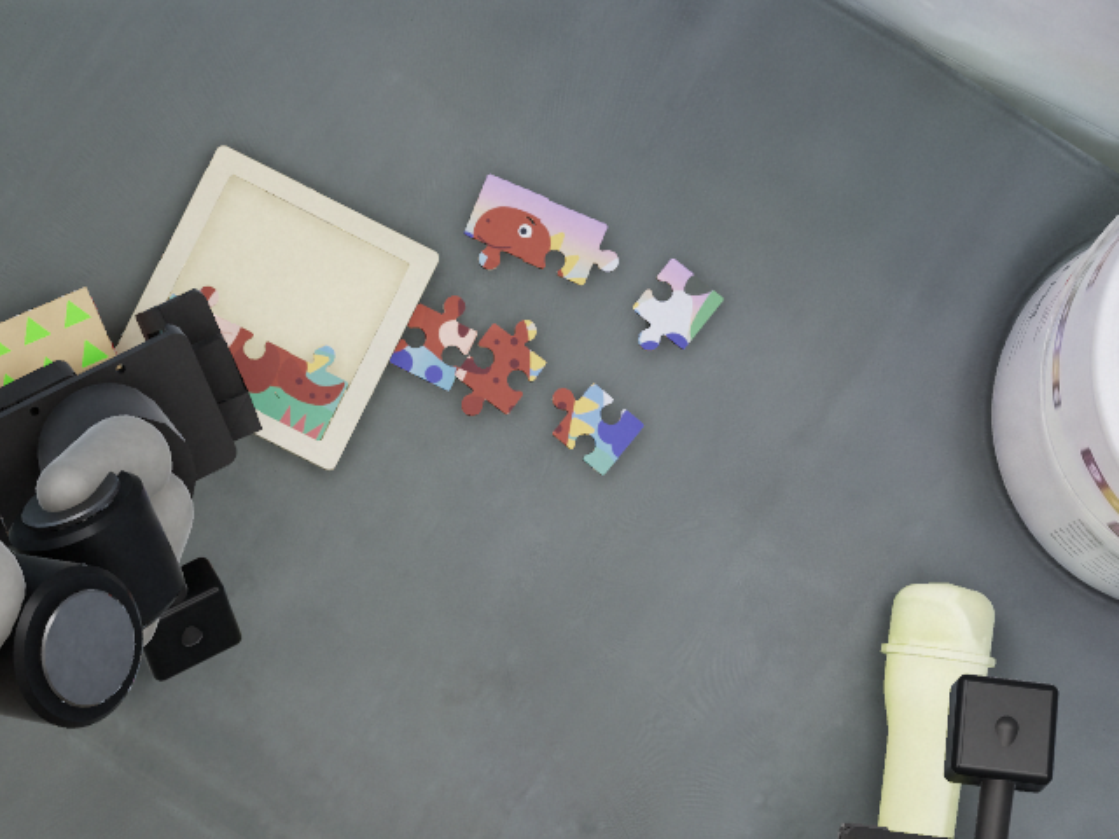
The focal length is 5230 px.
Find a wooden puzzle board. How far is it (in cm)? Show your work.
Location: (292, 287)
Endpoints: (164, 251), (386, 364)
Apparent span = √((386 − 164)² + (364 − 251)²) = 249 px
Physical span ≈ 11.0 cm
Distance = focal length × physical span ÷ apparent span = 5230 × 11.0 ÷ 249 = 231.0 cm
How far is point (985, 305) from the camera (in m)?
2.353
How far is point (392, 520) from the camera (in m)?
2.319
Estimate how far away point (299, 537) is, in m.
2.314
